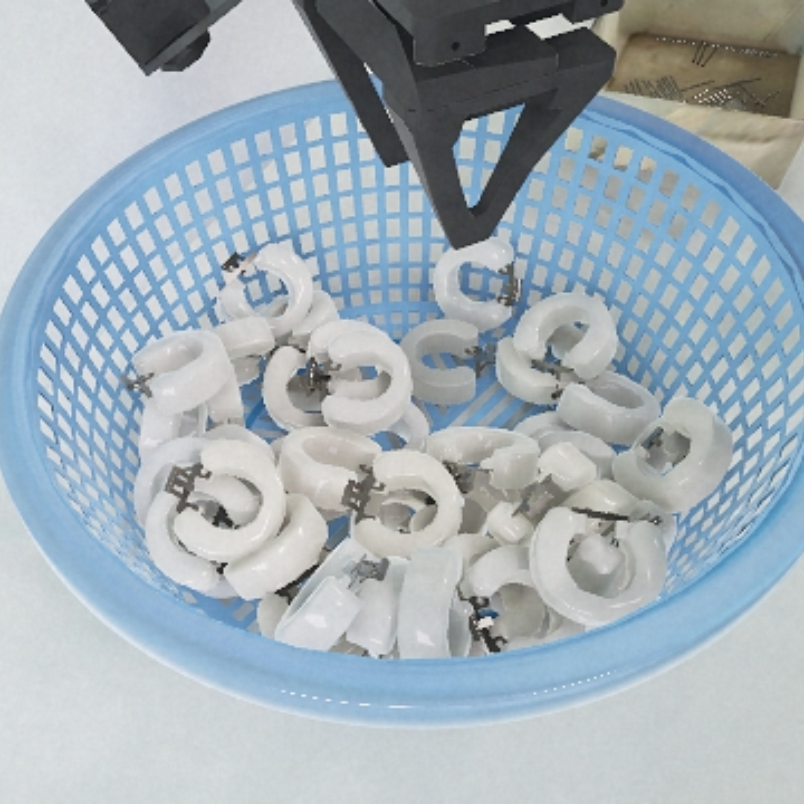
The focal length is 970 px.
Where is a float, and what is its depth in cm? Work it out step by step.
Location: (485, 311)
Endpoints: (435, 298), (513, 276)
Apparent span = √((513 - 435)² + (298 - 276)²) = 81 px
True span ≈ 3.6 cm
Depth = focal length × true span / apparent span = 970 × 3.6 / 81 = 43.1 cm
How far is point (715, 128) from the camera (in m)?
0.473
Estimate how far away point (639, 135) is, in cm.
37.6
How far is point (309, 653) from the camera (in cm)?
24.6
